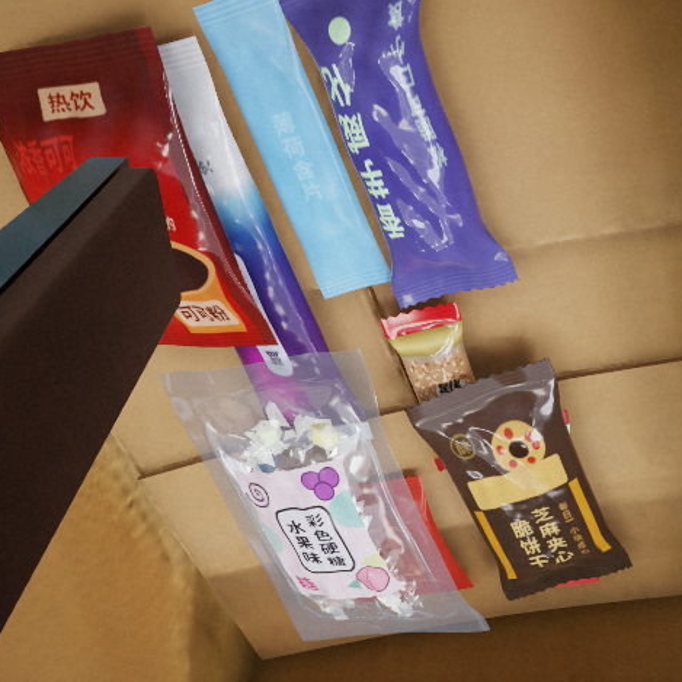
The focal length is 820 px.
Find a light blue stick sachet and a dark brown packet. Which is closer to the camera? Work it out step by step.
Light blue stick sachet: at (285, 92), depth ≈ 24.2 cm
Dark brown packet: at (515, 464), depth ≈ 29.1 cm
Comparison: 24.2 < 29.1
Answer: light blue stick sachet
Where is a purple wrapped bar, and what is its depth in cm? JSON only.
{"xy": [416, 221], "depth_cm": 24.6}
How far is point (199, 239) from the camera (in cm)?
25.3
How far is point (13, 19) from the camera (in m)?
0.239
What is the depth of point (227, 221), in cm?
25.8
